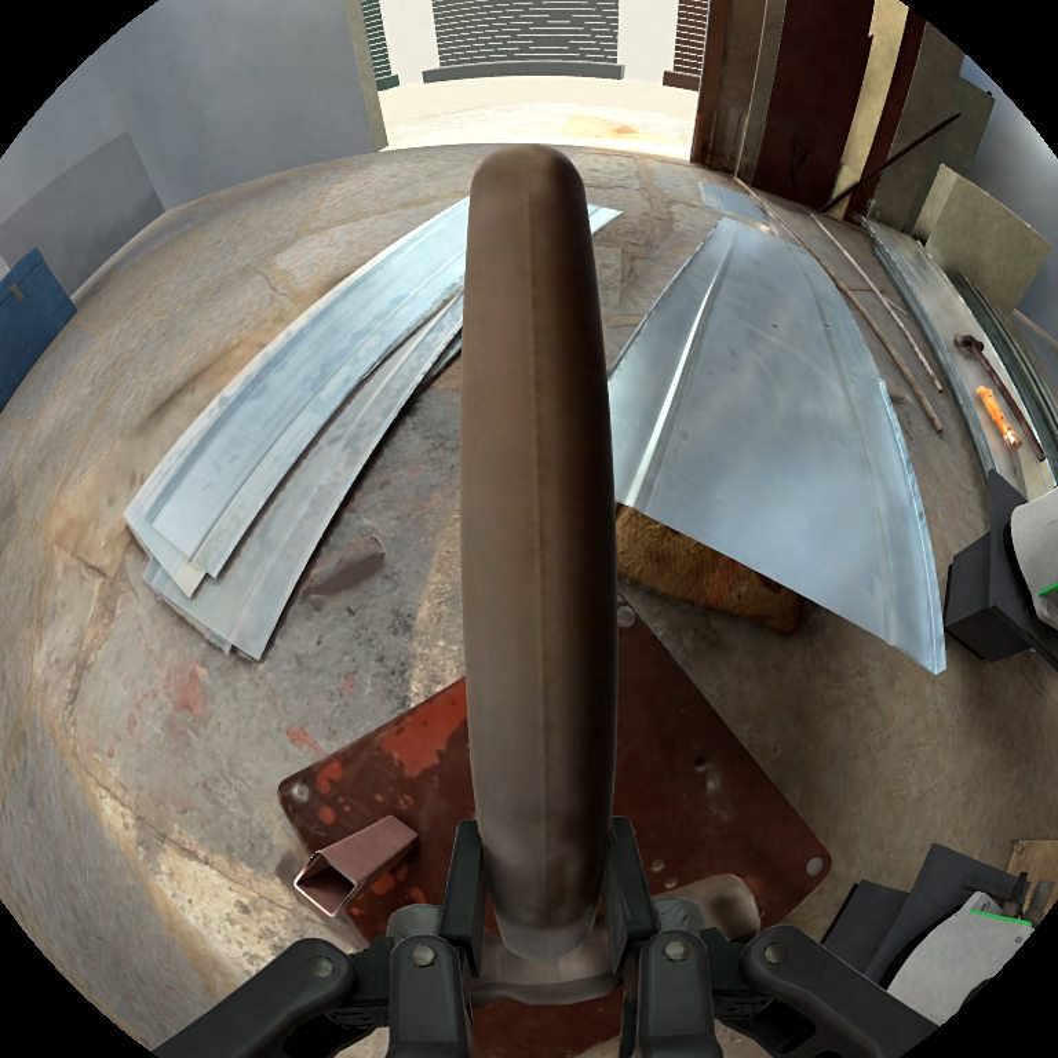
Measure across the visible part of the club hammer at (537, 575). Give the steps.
Actual span ≈ 3.3 cm
Edge pixels: (461, 577), (617, 573)
Span in pixels = √((617 - 461)² + (577 - 573)²) = 156 px
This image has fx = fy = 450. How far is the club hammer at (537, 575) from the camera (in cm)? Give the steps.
Distance from the camera = focal length · actual span / span in pixels = 450 · 3.3 / 156 = 9.5 cm
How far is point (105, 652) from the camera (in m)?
0.477
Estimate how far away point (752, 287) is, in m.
0.463
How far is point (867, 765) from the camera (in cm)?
38.4
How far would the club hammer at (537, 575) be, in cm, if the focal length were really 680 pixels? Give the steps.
Distance from the camera = focal length · actual span / span in pixels = 680 · 3.3 / 156 = 14.4 cm
